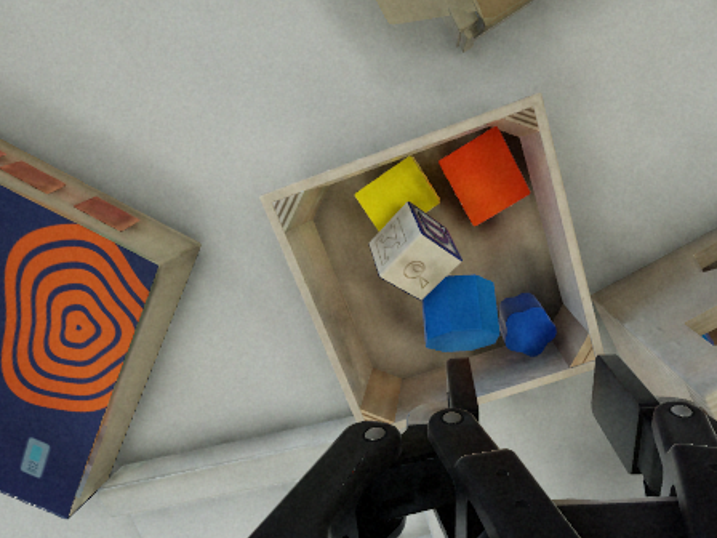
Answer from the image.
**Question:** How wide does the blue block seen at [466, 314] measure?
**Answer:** 3.8 cm

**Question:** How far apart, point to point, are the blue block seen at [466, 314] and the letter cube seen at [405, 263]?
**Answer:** 3.9 cm

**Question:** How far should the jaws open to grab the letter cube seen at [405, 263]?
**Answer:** 3.9 cm

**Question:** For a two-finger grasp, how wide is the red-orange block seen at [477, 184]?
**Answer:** 3.5 cm

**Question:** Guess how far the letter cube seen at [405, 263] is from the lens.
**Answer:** 24.4 cm

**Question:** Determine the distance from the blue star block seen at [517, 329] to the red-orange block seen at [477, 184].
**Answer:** 7.8 cm

